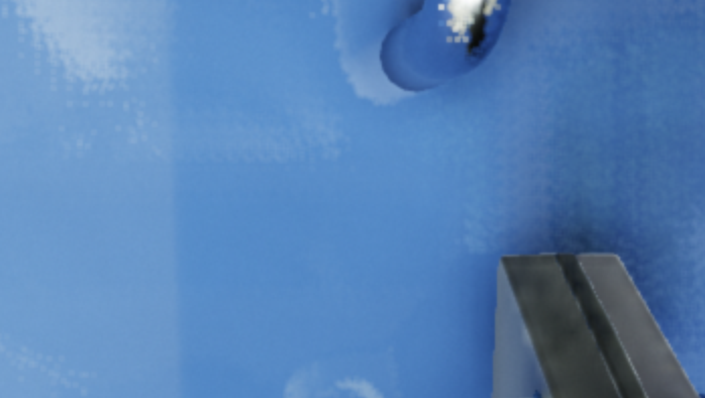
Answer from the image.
In camera coordinates, point 205,31 has a depth of 17.3 cm.
In camera coordinates, point 358,136 has a depth of 17.6 cm.
In camera coordinates, point 126,65 has a depth of 17.2 cm.
In camera coordinates, point 209,168 has a depth of 17.3 cm.
